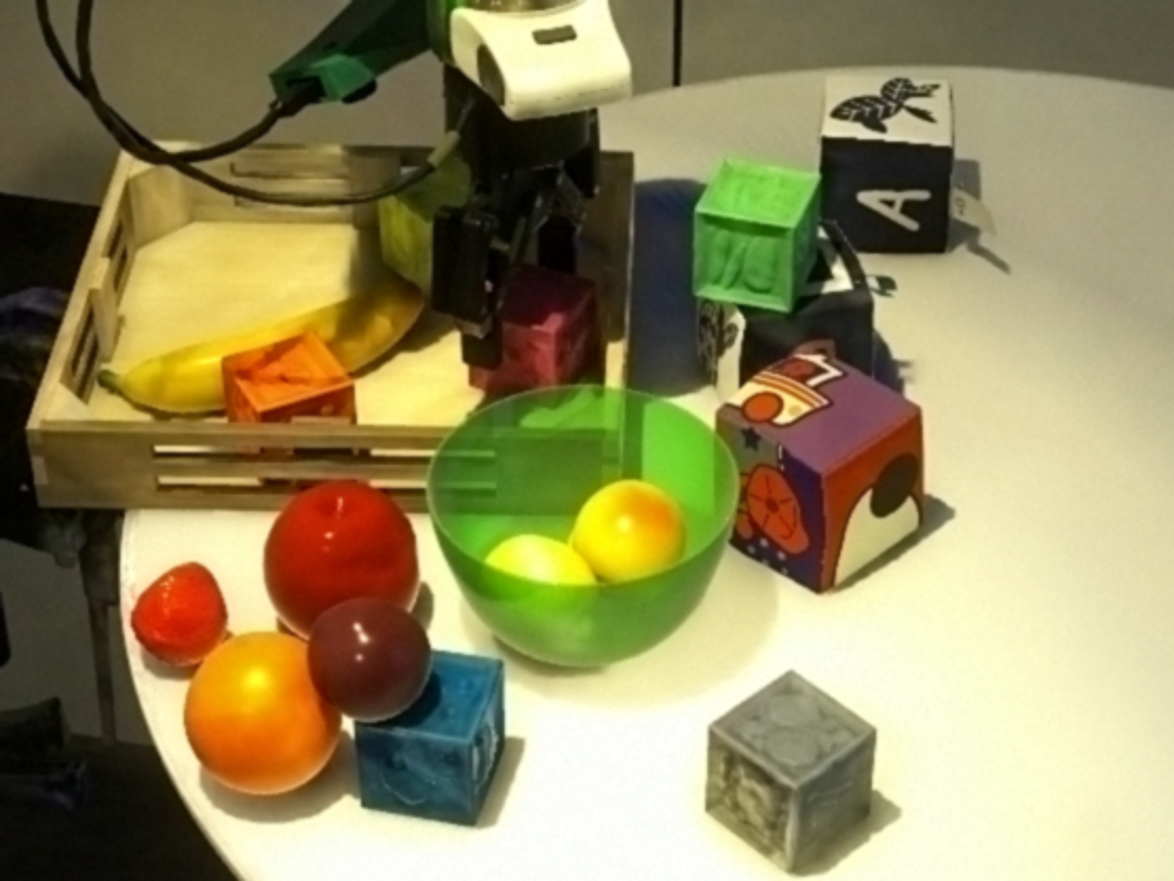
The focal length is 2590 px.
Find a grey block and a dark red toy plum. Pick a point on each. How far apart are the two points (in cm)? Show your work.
Grey block: at (799, 744), depth ≈ 113.2 cm
Dark red toy plum: at (374, 634), depth ≈ 112.0 cm
Gap in the image plane ≈ 19.0 cm
Depth gap = 113.2 - 112.0 = 1.2 cm
Distance = sqrt(gap in the image plane^2 + depth gap^2) = sqrt(19.0^2 + 1.2^2) = 19.0 cm
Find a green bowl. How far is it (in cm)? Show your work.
Position in the image: (520, 451)
Opposite edges: (427, 485), (722, 559)
Apparent size = sqrt((722 - 427)^2 + (559 - 485)^2) = 304 px
Physical size ≈ 14.9 cm
Distance from the camera = focal length * physical size / apparent size = 2590 * 14.9 / 304 = 126.9 cm
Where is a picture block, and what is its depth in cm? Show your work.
Position in the image: (868, 495)
Opposite edges: (809, 351), (839, 583)
Apparent size = sqrt((839 - 809)^2 + (583 - 351)^2) = 234 px
Physical size ≈ 11.9 cm
Distance from the camera = focal length * physical size / apparent size = 2590 * 11.9 / 234 = 131.7 cm
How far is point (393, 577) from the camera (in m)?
1.228
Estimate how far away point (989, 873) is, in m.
1.147
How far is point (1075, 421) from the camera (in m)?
1.409
